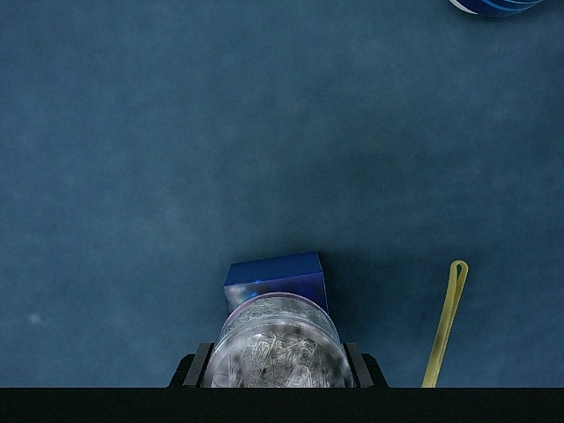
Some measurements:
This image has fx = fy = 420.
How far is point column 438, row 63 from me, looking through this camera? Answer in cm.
About 23.0 centimeters from the camera.

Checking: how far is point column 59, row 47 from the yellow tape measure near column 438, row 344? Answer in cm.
Straight line: 25.7 centimeters.

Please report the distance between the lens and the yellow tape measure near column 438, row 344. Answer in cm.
That's 22.1 centimeters.

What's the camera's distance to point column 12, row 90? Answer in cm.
Somewhere near 22.8 centimeters.

